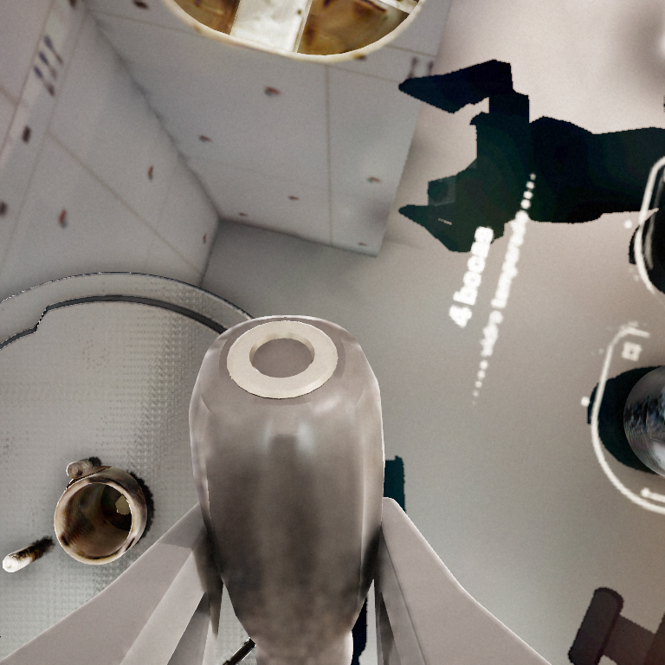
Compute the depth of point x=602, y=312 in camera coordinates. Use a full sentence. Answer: From where the picture was taken, point x=602, y=312 is about 24.2cm away.
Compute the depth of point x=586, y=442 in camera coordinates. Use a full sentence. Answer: From where the picture was taken, point x=586, y=442 is about 23.8cm away.
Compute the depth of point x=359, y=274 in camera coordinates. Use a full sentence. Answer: From where the picture was taken, point x=359, y=274 is about 24.4cm away.
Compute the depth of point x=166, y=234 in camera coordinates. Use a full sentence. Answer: From where the picture was taken, point x=166, y=234 is about 24.6cm away.
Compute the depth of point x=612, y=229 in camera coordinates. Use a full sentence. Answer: From where the picture was taken, point x=612, y=229 is about 24.5cm away.
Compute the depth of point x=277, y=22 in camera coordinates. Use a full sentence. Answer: From where the picture was taken, point x=277, y=22 is about 27.3cm away.
